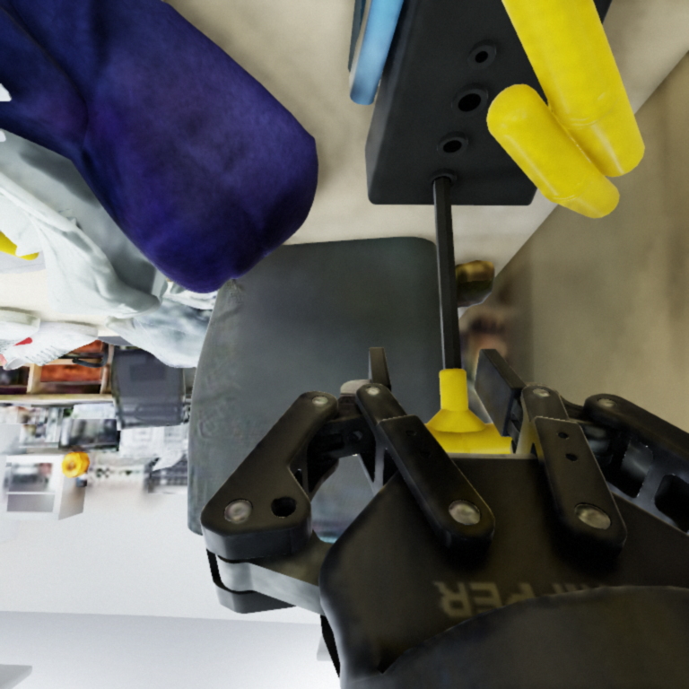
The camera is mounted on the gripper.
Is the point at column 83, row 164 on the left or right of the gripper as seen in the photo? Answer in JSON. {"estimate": "left"}
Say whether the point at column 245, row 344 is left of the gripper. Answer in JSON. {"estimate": true}
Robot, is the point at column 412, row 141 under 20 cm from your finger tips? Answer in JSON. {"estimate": true}
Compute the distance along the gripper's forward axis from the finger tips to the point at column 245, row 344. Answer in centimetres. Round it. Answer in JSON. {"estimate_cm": 19}
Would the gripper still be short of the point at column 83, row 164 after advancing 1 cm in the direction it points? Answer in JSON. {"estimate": true}
